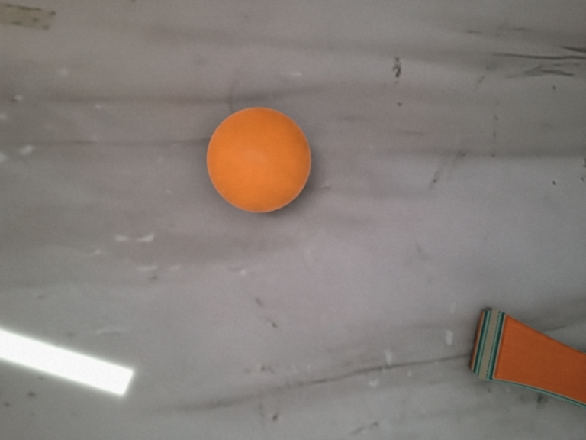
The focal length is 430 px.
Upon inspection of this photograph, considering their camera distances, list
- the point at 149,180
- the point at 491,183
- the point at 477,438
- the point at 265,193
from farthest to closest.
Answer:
the point at 491,183 > the point at 477,438 > the point at 149,180 > the point at 265,193

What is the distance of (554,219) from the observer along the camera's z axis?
8.85 inches

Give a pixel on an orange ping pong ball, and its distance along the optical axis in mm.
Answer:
(260, 158), 145 mm

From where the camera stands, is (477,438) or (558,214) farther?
(558,214)

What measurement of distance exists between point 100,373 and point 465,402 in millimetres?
157

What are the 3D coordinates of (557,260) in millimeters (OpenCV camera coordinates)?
(137, 21, 221)

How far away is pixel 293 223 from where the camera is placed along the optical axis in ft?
0.611

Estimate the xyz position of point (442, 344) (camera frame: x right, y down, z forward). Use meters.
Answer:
(0.069, 0.057, 0.197)

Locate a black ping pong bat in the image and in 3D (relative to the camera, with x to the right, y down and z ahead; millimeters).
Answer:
(495, 345), at (88, 55, 186)

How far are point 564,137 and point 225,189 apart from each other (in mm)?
195

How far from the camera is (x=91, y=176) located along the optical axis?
0.167 meters

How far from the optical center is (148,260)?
0.168m

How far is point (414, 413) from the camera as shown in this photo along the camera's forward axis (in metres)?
0.188

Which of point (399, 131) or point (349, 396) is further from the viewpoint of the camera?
point (399, 131)

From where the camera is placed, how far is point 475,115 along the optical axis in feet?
0.726

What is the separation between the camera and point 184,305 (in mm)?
169

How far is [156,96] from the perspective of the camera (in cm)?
17.9

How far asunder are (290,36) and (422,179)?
3.64 inches

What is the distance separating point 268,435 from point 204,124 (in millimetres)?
130
